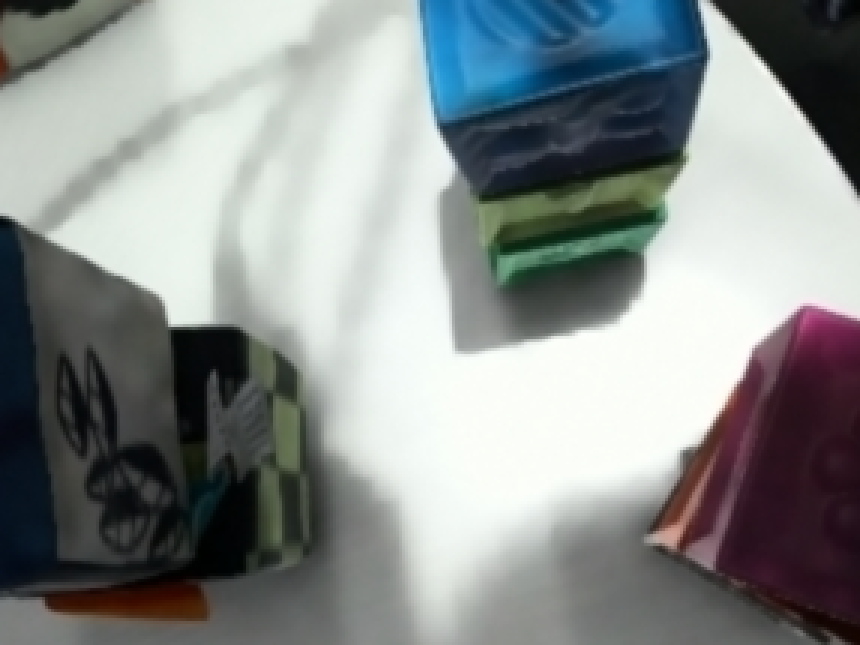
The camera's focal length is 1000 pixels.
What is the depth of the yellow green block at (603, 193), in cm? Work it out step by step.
Actual size: about 5.4 cm
Endpoints: (476, 220), (676, 178)
Apparent size = sqrt((676 - 476)^2 + (220 - 178)^2) = 204 px
Depth = focal length * actual size / apparent size = 1000 * 5.4 / 204 = 26.5 cm
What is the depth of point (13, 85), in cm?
39.4
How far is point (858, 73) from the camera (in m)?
1.066
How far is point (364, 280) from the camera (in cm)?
36.7
